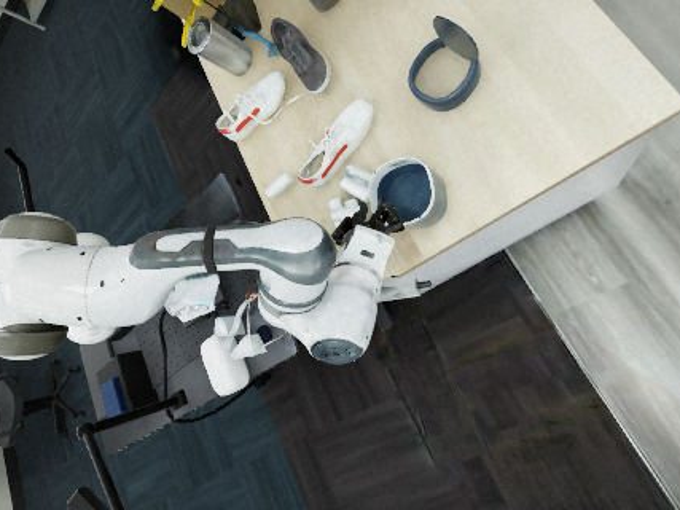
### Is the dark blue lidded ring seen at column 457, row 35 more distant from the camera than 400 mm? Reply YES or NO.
YES

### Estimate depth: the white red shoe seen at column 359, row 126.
891 mm

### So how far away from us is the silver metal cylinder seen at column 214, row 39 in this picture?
988 mm

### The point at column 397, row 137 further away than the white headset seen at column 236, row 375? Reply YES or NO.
NO

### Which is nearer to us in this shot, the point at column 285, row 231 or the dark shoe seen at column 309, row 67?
the point at column 285, row 231

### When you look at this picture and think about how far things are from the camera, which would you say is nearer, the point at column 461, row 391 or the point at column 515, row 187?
the point at column 515, row 187

